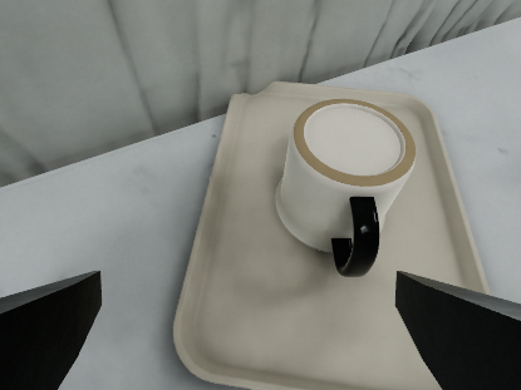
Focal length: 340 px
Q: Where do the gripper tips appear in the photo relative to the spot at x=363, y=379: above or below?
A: The gripper tips appear above the spot at x=363, y=379 in the photo.
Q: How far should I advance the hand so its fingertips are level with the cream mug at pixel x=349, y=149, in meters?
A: The forward offset of the cream mug at pixel x=349, y=149 from the gripper's fingertips along the gripper's axis is 0.103 meters.
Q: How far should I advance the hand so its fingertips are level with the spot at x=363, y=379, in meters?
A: The forward offset of the spot at x=363, y=379 from the gripper's fingertips along the gripper's axis is 0.081 meters.
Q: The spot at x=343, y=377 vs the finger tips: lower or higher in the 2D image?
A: The spot at x=343, y=377 is lower in the 2D image.
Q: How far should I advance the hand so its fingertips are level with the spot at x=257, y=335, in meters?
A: The forward offset of the spot at x=257, y=335 from the gripper's fingertips along the gripper's axis is 0.096 meters.
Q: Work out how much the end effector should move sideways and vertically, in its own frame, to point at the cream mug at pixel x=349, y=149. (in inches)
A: The in-plane displacement from the gripper axis to the cream mug at pixel x=349, y=149 amounts to 2.4 inches to the right and 1.4 inches up.
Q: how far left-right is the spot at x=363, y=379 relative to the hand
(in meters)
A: The lateral move that lines the hand up with the spot at x=363, y=379 is 0.064 meters to the right.
